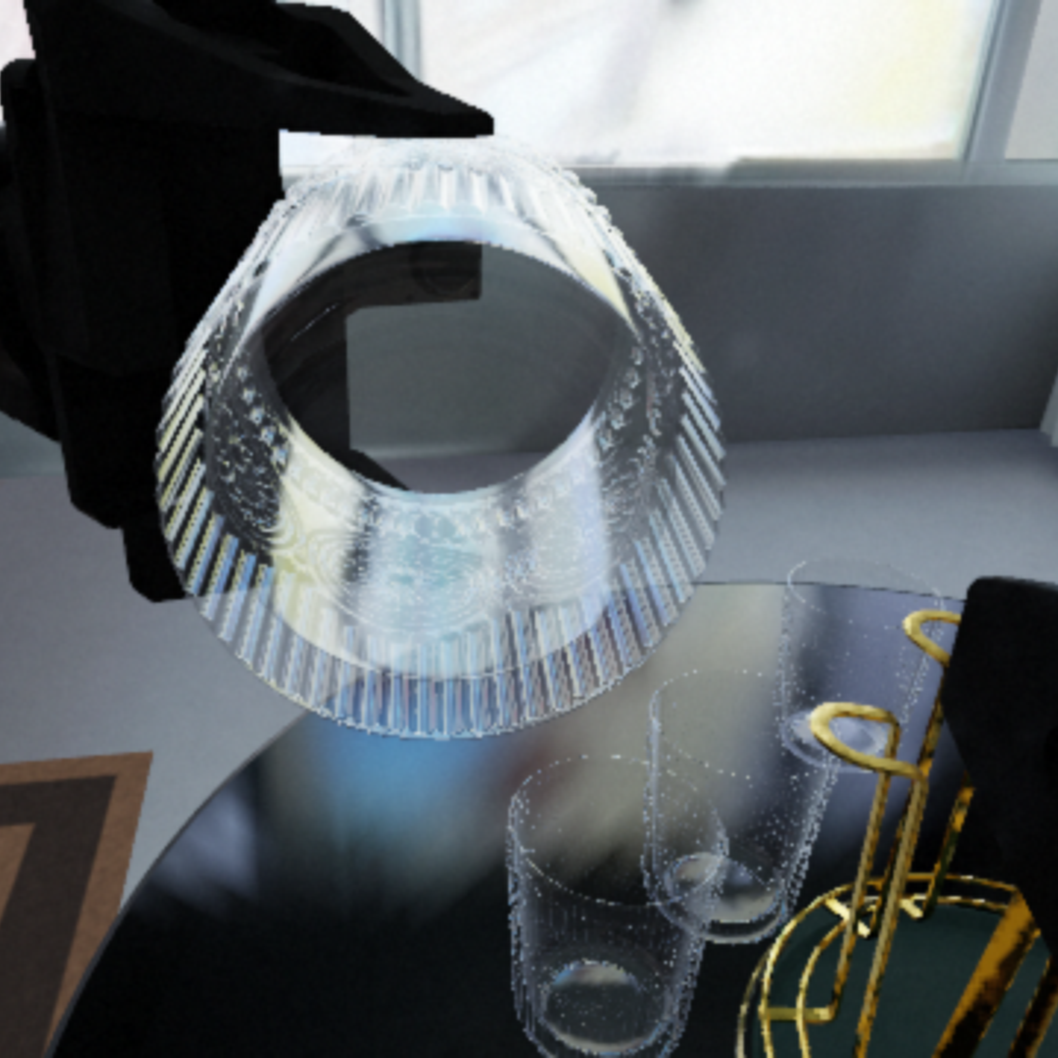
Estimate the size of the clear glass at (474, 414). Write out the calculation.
True span ≈ 7.5 cm
Edges: (293, 702), (605, 209)
Apparent span = √((605 − 293)² + (702 − 209)²) = 583 px
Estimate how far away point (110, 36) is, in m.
0.16
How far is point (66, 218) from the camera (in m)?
0.19
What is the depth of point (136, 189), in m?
0.19
